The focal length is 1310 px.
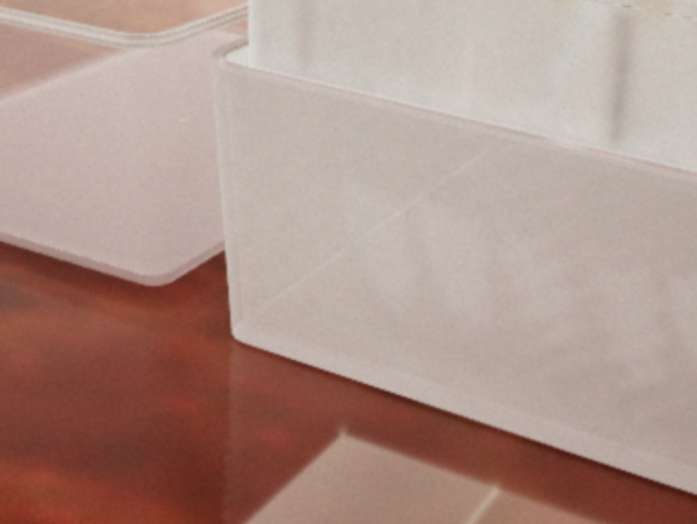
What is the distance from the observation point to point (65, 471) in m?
0.157

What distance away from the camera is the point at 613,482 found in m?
0.156

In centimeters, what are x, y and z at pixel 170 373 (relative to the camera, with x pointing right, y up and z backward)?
(-2.3, -1.5, -17.6)

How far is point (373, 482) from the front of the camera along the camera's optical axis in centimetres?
15.6

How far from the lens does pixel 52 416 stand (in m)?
0.167

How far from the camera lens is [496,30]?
14.5 centimetres

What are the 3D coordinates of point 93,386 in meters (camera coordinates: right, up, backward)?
(-0.033, -0.016, -0.174)

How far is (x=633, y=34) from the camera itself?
137mm

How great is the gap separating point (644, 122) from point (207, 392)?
0.068 metres

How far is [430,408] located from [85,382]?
4.5 centimetres

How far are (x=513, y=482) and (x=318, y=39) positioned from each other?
5.8 cm

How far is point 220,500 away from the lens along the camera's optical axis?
153 mm

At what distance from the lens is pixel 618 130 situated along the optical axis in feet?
0.465

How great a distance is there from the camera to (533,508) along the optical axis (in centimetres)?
15.1

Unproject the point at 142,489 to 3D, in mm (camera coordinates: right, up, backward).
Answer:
(-23, -26, -154)
